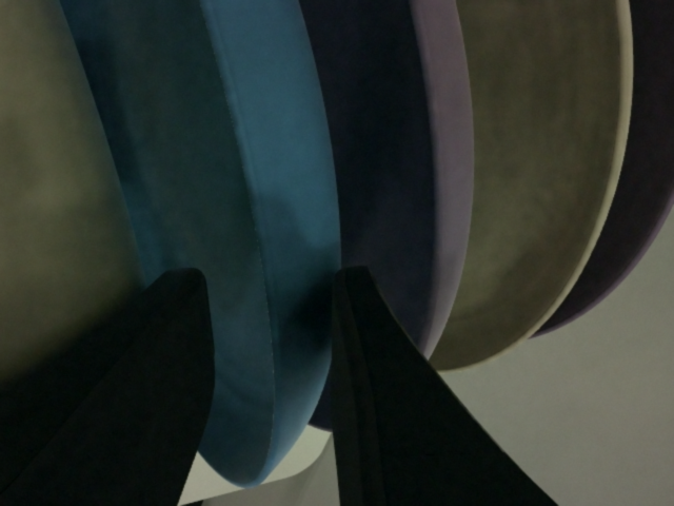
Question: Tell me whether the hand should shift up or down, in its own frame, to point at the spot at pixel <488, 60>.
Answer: Shift up.

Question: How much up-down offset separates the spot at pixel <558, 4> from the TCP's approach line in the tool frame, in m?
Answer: 0.044 meters up.

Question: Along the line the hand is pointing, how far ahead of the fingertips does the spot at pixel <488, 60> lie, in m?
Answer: The spot at pixel <488, 60> is 0.086 meters ahead.

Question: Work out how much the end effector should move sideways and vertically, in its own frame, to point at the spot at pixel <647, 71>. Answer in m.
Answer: It's 0.098 meters right and 0.027 meters up in the gripper's frame.

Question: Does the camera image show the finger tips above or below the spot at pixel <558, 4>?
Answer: In the camera image, the finger tips are below the spot at pixel <558, 4>.

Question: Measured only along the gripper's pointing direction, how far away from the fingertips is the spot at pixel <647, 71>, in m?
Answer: About 0.074 meters.

